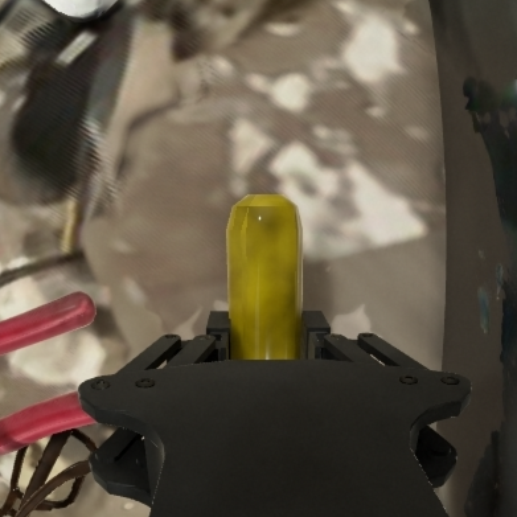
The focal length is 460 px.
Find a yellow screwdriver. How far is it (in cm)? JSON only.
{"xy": [274, 280], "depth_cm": 14.7}
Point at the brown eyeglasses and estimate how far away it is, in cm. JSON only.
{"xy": [45, 468], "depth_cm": 16.7}
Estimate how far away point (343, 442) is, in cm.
7.5
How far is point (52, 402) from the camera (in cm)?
15.9
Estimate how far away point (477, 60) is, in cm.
15.5
